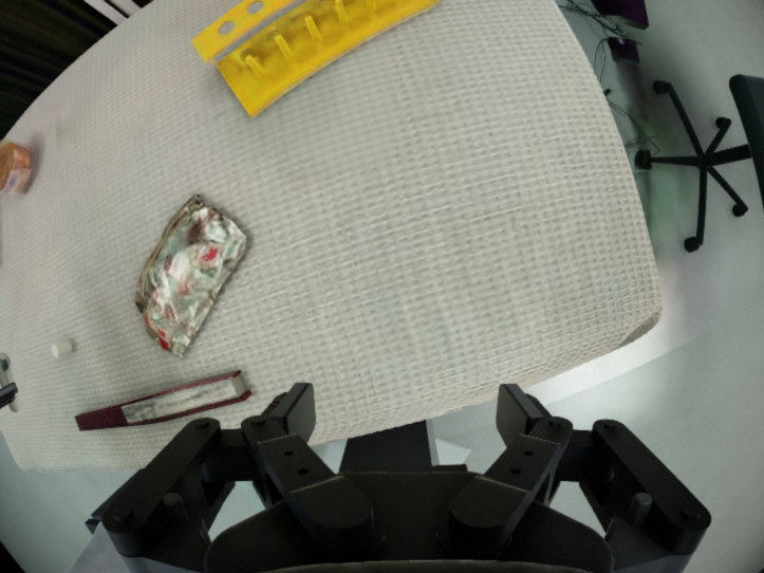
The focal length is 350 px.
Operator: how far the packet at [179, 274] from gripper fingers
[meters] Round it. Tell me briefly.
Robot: The packet at [179, 274] sits 0.27m from the gripper's fingertips.
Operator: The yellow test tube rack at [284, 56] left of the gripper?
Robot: yes
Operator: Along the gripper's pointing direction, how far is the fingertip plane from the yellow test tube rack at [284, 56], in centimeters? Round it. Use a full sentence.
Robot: Measured along the approach axis, the fingertips are short of the yellow test tube rack at [284, 56] by 17cm.
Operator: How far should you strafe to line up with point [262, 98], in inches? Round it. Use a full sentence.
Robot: To be in line with point [262, 98], the fingertips should slide 6in to the left.
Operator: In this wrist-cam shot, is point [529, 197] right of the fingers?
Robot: yes
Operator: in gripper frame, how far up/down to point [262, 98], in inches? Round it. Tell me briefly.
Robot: Move the gripper 9in up.
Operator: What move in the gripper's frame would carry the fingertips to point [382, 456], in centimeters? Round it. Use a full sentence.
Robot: The gripper should go 3cm to the left, 24cm down and 32cm forward.
